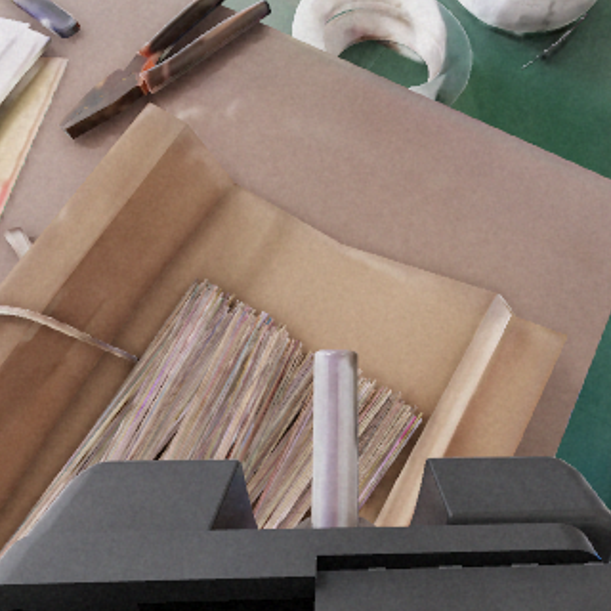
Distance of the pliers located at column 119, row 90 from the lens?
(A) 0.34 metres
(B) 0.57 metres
(A)

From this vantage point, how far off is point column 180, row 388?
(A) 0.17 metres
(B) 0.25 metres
(B)

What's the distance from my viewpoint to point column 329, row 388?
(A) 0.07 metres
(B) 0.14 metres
(B)

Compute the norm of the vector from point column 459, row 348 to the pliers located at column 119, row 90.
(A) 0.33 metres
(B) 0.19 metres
(A)

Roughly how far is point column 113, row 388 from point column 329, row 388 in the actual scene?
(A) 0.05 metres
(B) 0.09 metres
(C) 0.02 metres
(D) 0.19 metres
(D)

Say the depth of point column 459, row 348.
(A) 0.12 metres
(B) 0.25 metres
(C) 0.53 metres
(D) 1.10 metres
(B)

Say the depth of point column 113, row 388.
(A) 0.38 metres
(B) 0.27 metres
(B)

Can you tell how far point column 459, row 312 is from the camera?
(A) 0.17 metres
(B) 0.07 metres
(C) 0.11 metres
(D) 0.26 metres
(D)

